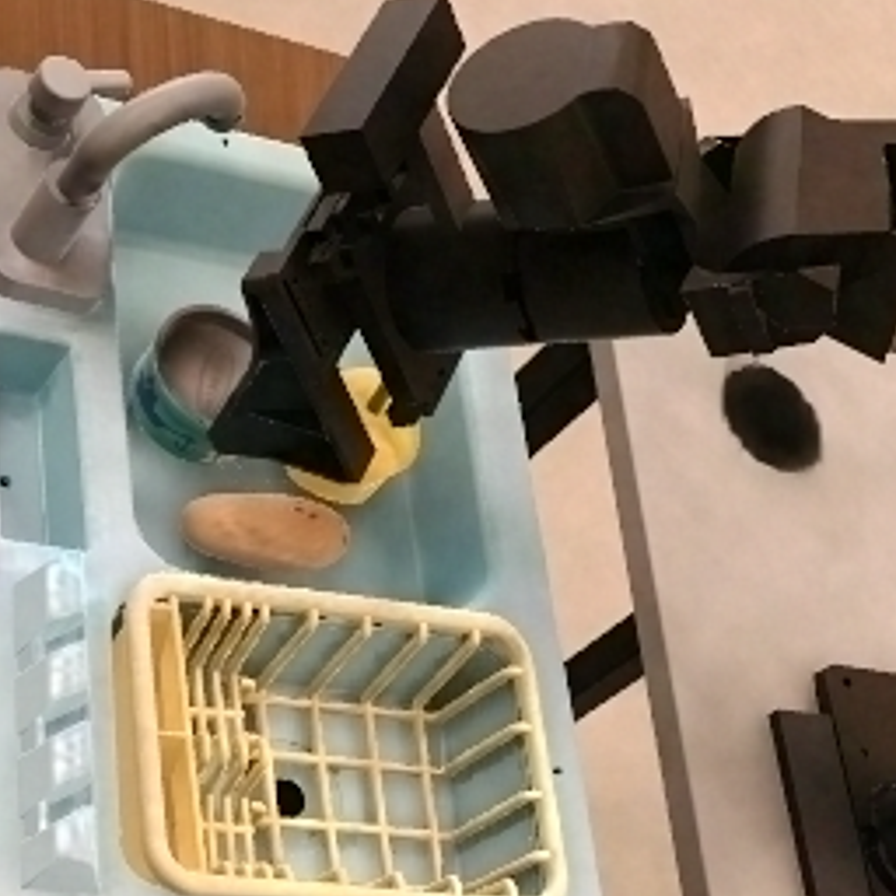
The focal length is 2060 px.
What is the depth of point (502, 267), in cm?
75.8
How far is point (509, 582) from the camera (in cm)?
89.2
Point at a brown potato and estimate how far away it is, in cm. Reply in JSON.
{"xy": [215, 519], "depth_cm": 86.5}
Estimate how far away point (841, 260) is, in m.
0.704
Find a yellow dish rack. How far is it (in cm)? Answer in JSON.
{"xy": [152, 785], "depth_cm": 75.1}
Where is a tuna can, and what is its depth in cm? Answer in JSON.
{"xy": [162, 421], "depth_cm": 88.9}
